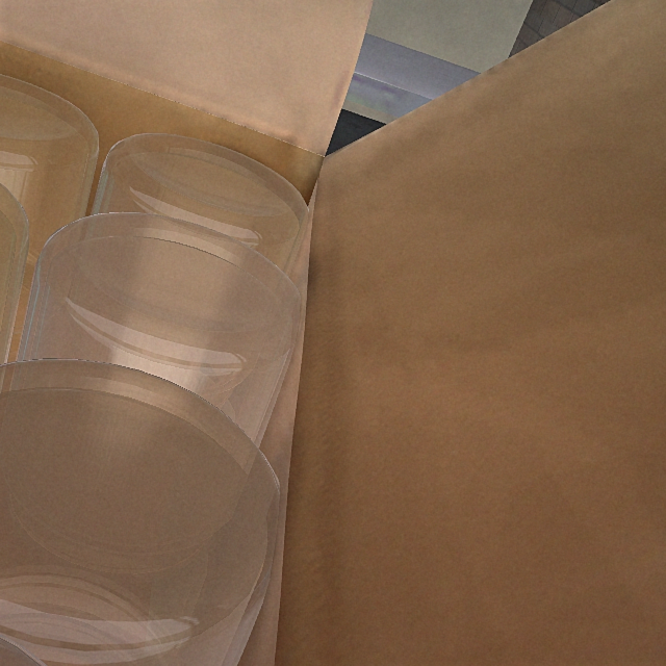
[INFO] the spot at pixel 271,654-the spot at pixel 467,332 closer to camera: The spot at pixel 271,654
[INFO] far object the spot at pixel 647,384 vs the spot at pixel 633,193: The spot at pixel 633,193
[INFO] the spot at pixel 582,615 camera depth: 8.2 centimetres
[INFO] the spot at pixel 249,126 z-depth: 26.4 centimetres
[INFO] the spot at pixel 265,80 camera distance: 27.1 centimetres
